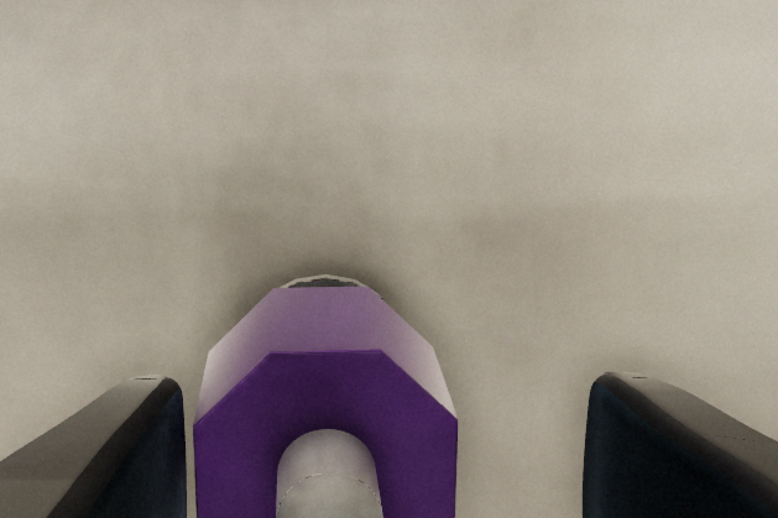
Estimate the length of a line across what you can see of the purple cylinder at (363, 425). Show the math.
Real size ≈ 2.4 cm
Endpoints: (192, 425), (457, 425)
Size in the image = 457 - 192 = 265 px
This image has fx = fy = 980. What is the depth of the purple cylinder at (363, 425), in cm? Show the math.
Distance = focal length · real size / size in the image = 980 · 2.4 / 265 = 8.9 cm
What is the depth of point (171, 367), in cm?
11.7
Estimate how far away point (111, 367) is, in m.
0.117
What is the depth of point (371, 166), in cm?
11.3
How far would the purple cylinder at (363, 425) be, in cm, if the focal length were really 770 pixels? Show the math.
Distance = focal length · real size / size in the image = 770 · 2.4 / 265 = 7.0 cm
